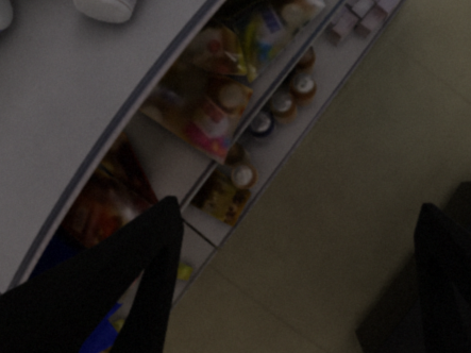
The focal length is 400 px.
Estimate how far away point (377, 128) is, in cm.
105.4
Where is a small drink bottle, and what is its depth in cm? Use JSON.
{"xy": [306, 89], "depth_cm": 85.4}
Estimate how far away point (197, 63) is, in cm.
59.4
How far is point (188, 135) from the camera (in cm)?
59.0
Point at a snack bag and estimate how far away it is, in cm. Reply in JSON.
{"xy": [194, 91], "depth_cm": 59.3}
